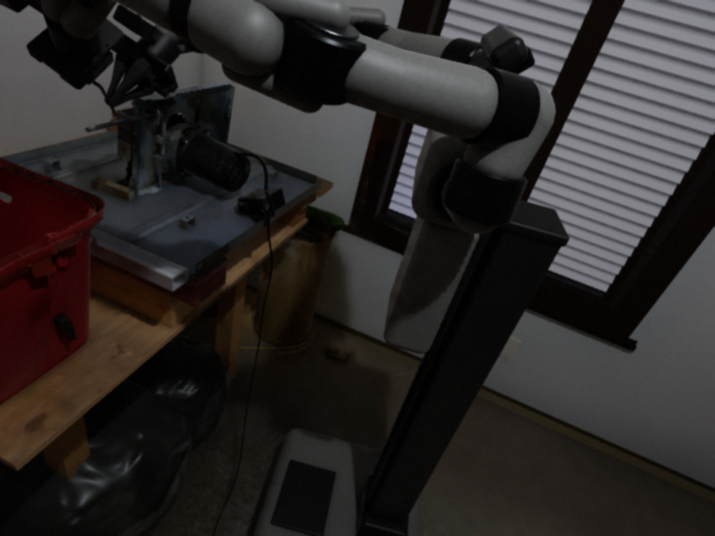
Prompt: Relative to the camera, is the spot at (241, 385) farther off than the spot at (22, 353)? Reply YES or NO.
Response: YES.

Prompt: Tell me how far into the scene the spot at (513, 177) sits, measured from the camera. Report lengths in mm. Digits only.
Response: 569

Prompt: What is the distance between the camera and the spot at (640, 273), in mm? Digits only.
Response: 1632

